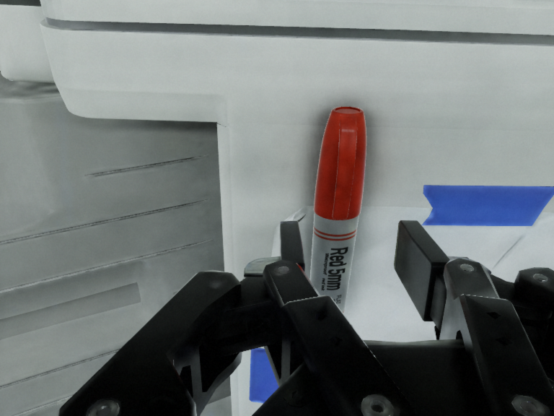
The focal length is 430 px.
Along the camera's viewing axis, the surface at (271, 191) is 212 millimetres out.
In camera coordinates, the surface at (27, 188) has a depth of 270 millimetres.
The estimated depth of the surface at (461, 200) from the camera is 215 millimetres.
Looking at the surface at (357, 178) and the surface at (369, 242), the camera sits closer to the surface at (357, 178).
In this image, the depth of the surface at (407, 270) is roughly 157 millimetres.
